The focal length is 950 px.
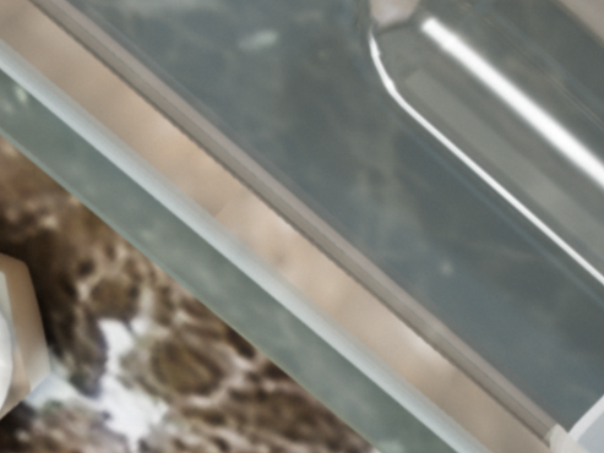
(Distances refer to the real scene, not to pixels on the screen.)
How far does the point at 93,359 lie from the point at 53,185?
2.0 cm

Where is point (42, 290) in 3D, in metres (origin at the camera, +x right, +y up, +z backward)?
(-0.028, -0.007, -0.103)

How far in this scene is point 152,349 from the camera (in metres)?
0.104

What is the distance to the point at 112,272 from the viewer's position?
0.103 meters

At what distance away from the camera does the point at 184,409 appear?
4.11 inches

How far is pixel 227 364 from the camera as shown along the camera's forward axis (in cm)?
10.4

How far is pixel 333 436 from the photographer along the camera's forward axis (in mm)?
105

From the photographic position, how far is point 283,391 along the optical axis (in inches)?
4.12

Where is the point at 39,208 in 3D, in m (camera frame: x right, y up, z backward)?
(-0.028, 0.002, -0.102)

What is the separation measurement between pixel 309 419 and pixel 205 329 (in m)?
0.015

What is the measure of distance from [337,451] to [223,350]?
0.056ft

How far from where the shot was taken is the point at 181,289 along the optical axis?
103 millimetres

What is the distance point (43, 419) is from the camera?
104mm

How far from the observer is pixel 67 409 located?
104 millimetres

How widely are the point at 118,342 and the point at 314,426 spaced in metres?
0.024

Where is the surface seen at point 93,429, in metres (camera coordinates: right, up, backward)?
(-0.023, -0.023, -0.104)

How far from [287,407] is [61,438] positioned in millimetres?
25
